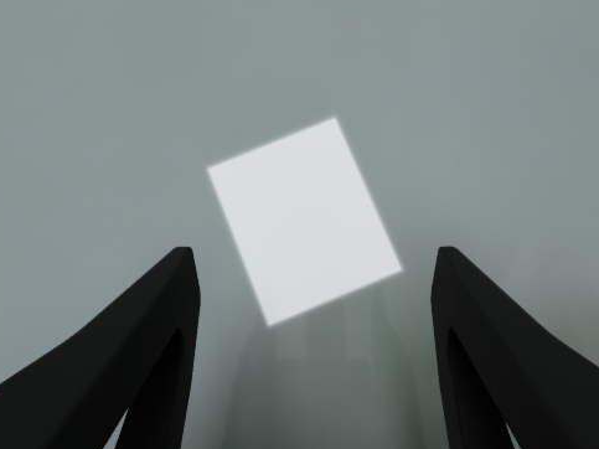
depth from camera for point <409, 289>
[cm] Reply in plain English.

The depth is 17.6 centimetres.

depth from camera for point <84, 247>
[cm] Reply in plain English.

The depth is 18.3 centimetres.

depth from camera for point <557, 397>
[cm] Reply in plain English.

The depth is 5.9 centimetres.

